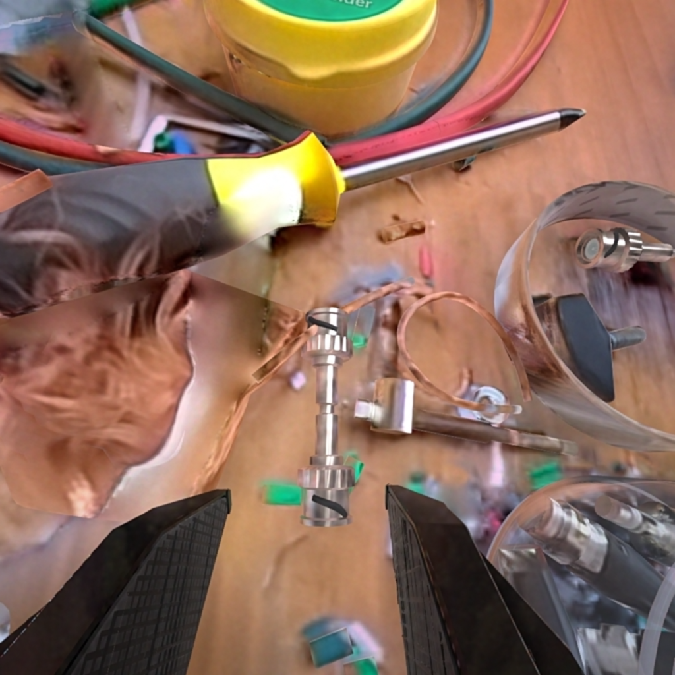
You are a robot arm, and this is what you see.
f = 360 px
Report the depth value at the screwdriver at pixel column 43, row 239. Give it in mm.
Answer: about 85 mm
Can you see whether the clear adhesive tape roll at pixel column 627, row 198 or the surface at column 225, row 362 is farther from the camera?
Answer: the clear adhesive tape roll at pixel column 627, row 198
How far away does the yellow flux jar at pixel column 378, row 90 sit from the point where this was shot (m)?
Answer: about 0.114 m
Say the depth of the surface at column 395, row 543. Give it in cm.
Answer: about 6.6 cm
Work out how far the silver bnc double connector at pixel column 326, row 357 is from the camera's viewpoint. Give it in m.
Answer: about 0.097 m
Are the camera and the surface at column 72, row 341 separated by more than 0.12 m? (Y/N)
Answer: N
